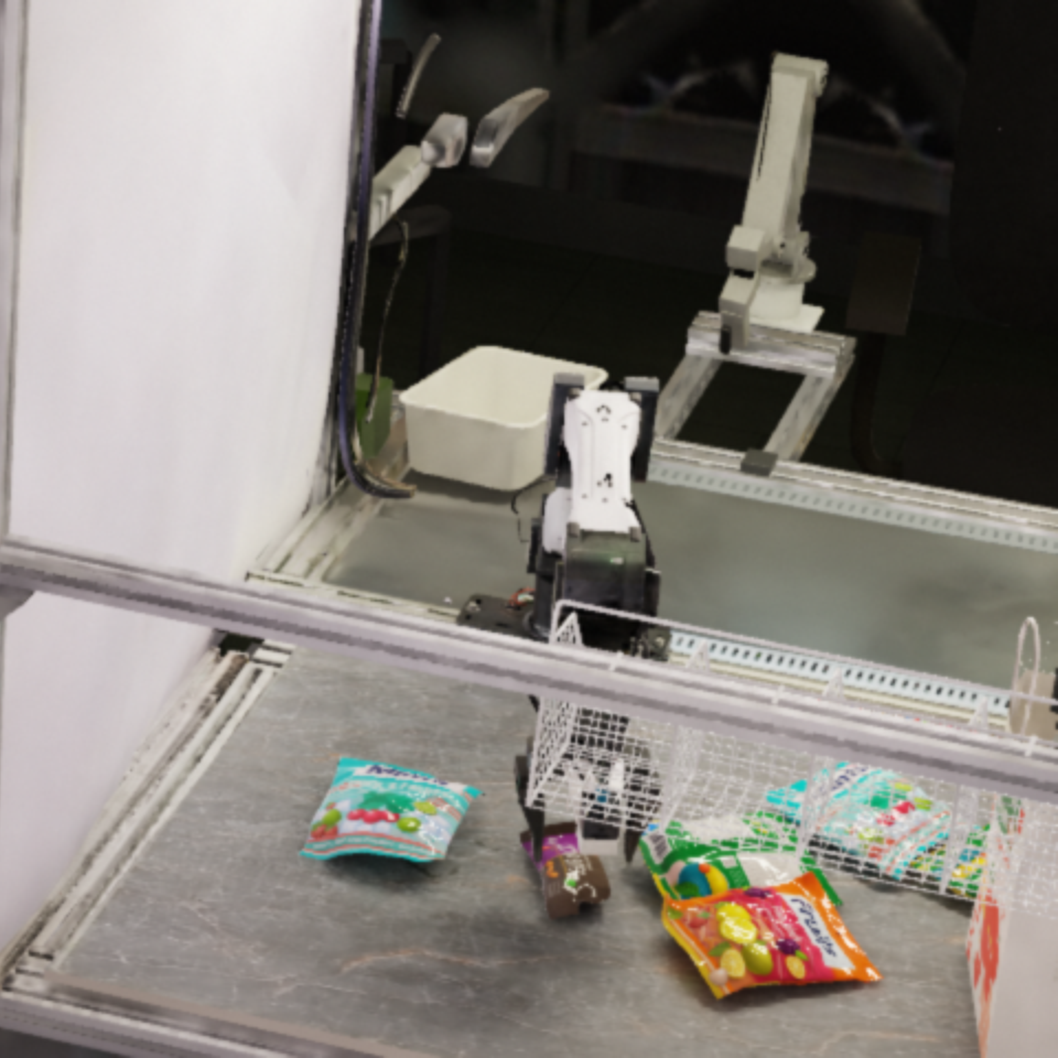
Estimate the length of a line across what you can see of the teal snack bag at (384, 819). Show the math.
True span ≈ 12.2 cm
Opposite edges: (322, 803), (451, 836)
Span in pixels = √((451 − 322)² + (836 − 803)²) = 133 px
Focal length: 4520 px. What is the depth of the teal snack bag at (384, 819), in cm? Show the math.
Distance from the camera = focal length × true span / span in pixels = 4520 × 12.2 / 133 = 414.6 cm
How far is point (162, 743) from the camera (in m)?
4.172
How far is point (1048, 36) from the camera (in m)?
5.531
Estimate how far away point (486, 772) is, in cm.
407.2
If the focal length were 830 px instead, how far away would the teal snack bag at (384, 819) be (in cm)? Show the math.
Distance from the camera = focal length × true span / span in pixels = 830 × 12.2 / 133 = 76.1 cm
